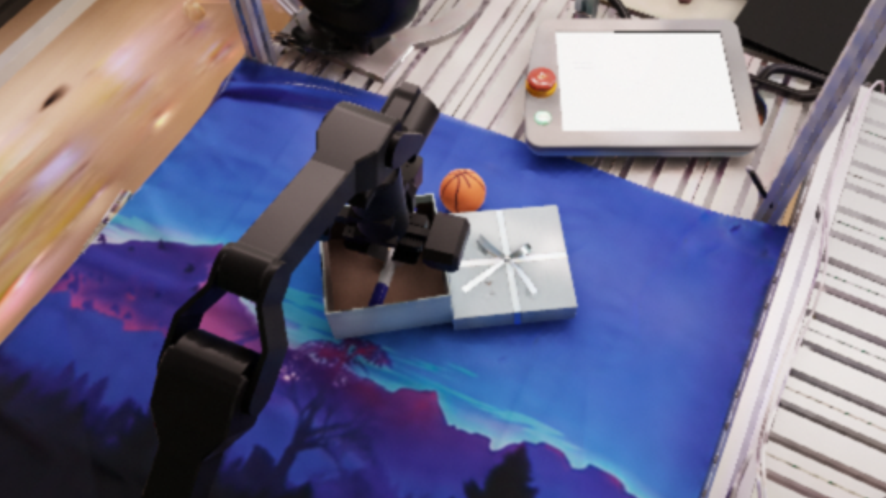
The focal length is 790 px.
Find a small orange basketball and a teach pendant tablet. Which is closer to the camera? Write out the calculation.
Small orange basketball: at (459, 195), depth ≈ 101.3 cm
Teach pendant tablet: at (616, 72), depth ≈ 114.2 cm
Comparison: 101.3 < 114.2
Answer: small orange basketball
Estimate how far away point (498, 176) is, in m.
1.093
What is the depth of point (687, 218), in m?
1.062
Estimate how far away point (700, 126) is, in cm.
109.5
